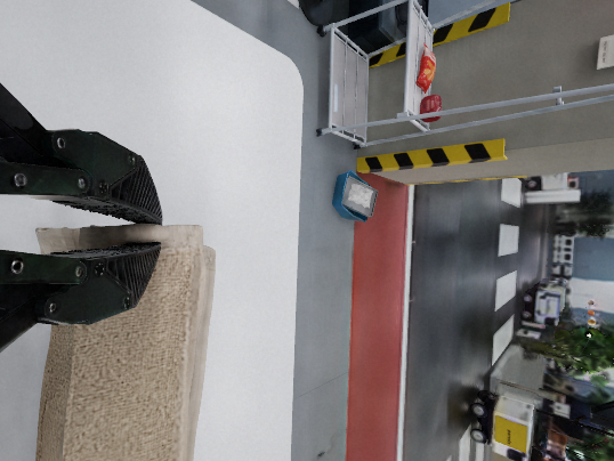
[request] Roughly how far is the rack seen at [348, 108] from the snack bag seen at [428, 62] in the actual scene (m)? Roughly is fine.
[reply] 0.4
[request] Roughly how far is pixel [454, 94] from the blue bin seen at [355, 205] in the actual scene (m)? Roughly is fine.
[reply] 0.8
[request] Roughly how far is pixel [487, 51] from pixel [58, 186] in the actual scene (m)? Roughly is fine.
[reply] 2.0
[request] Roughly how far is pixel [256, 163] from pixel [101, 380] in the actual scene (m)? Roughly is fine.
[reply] 0.3
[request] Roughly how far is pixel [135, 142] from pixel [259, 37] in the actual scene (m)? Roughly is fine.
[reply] 1.4
